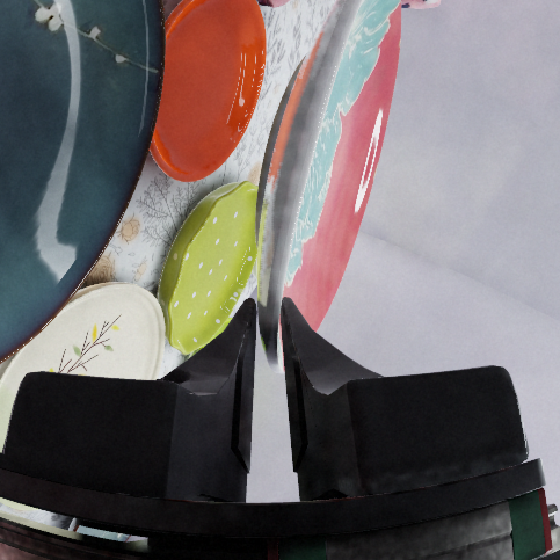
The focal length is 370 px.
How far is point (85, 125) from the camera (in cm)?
15.7
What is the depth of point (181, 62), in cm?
21.6
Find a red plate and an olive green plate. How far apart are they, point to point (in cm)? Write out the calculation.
Red plate: pixel (313, 146), depth ~ 8.9 cm
Olive green plate: pixel (219, 227), depth ~ 37.6 cm
Difference in the image plane ~ 6.9 cm
Depth difference = 37.6 - 8.9 = 28.7 cm
Straight-line distance = sqrt(difference in the image plane**2 + depth difference**2) = sqrt(6.9**2 + 28.7**2) = 29.5 cm
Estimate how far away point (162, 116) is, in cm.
22.6
